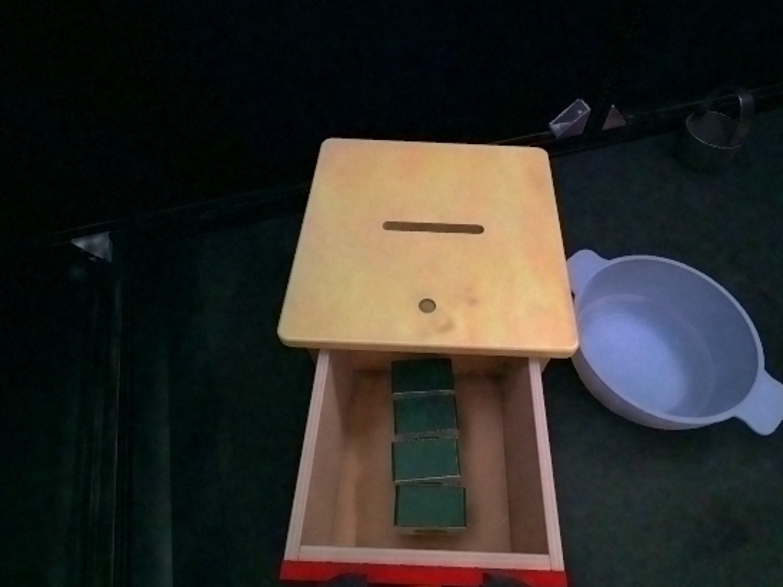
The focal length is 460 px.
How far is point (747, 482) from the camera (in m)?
0.297
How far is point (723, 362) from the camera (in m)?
0.319
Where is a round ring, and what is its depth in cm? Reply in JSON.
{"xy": [699, 154], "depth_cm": 44.4}
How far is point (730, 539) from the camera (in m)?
0.279
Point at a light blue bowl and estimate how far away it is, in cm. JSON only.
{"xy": [665, 352], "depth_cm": 34.5}
